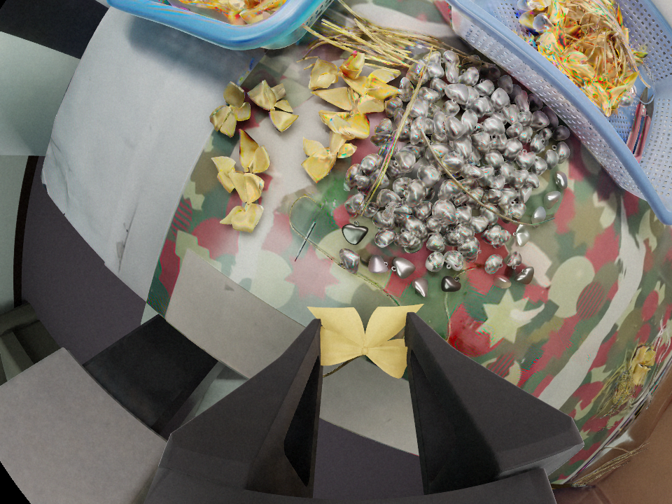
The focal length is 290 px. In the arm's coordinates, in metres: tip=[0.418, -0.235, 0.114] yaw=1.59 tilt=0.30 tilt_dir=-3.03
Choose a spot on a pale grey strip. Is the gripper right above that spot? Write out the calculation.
Pale grey strip: at (218, 321)
Going straight down, the gripper lands at: (364, 264)
Error right in the image ≈ -0.126 m
Error up in the image ≈ -0.051 m
Image right, in the arm's axes = (cos(yaw), sin(yaw)) = (cos(1.59), sin(1.59)) = (-0.019, 1.000)
Image up, in the arm's axes = (-sin(yaw), cos(yaw)) = (-1.000, -0.019)
Move = error right × image right + error up × image up = -0.126 × (-0.019, 1.000) + (-0.051) × (-1.000, -0.019) = (0.053, -0.125) m
Goal = tip + move = (0.418, -0.235) + (0.053, -0.125) = (0.471, -0.360) m
Distance to move = √(0.053² + (-0.125)²) = 0.136 m
Lined up (within 0.02 m)? 0.136 ≥ 0.02, so no
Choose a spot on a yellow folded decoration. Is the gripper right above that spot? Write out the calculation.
Yellow folded decoration: at (362, 129)
Going straight down, the gripper lands at: (364, 264)
Error right in the image ≈ 0.000 m
Error up in the image ≈ 0.095 m
Image right, in the arm's axes = (cos(yaw), sin(yaw)) = (cos(1.59), sin(1.59)) = (-0.019, 1.000)
Image up, in the arm's axes = (-sin(yaw), cos(yaw)) = (-1.000, -0.019)
Move = error right × image right + error up × image up = 0.000 × (-0.019, 1.000) + 0.095 × (-1.000, -0.019) = (-0.095, -0.002) m
Goal = tip + move = (0.418, -0.235) + (-0.095, -0.002) = (0.323, -0.237) m
Distance to move = √((-0.095)² + (-0.002)²) = 0.095 m
Lined up (within 0.02 m)? 0.095 ≥ 0.02, so no
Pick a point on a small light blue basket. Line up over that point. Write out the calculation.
Small light blue basket: at (474, 13)
Going straight down, the gripper lands at: (364, 264)
Error right in the image ≈ 0.065 m
Error up in the image ≈ 0.156 m
Image right, in the arm's axes = (cos(yaw), sin(yaw)) = (cos(1.59), sin(1.59)) = (-0.019, 1.000)
Image up, in the arm's axes = (-sin(yaw), cos(yaw)) = (-1.000, -0.019)
Move = error right × image right + error up × image up = 0.065 × (-0.019, 1.000) + 0.156 × (-1.000, -0.019) = (-0.157, 0.062) m
Goal = tip + move = (0.418, -0.235) + (-0.157, 0.062) = (0.261, -0.173) m
Distance to move = √((-0.157)² + 0.062²) = 0.169 m
Lined up before moving (within 0.02 m)? 0.169 ≥ 0.02, so no
